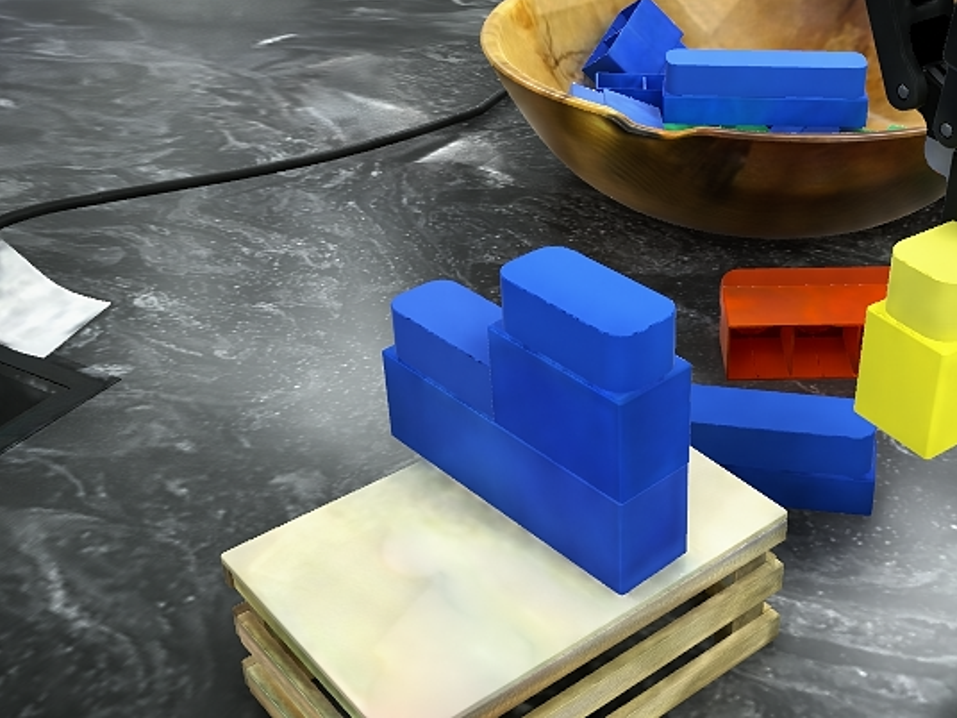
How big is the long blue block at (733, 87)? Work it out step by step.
Physical span ≈ 12.5 cm
Edge pixels: (662, 86), (865, 89)
Apparent span = √((865 − 662)² + (89 − 86)²) = 203 px
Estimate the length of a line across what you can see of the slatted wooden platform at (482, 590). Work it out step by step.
Physical span ≈ 18.3 cm
Edge pixels: (243, 602), (781, 577)
Apparent span = √((781 − 243)² + (602 − 577)²) = 539 px
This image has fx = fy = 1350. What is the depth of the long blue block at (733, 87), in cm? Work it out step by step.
Depth = focal length × physical span / apparent span = 1350 × 12.5 / 203 = 83.1 cm
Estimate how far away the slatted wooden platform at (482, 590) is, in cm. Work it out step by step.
Depth = focal length × physical span / apparent span = 1350 × 18.3 / 539 = 45.8 cm
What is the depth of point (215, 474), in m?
0.588
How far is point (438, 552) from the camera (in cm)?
45.6
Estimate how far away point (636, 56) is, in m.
0.901
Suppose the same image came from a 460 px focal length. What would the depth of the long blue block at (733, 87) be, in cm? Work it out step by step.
Depth = focal length × physical span / apparent span = 460 × 12.5 / 203 = 28.3 cm
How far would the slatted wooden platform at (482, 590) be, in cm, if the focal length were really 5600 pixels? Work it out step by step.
Depth = focal length × physical span / apparent span = 5600 × 18.3 / 539 = 190.1 cm
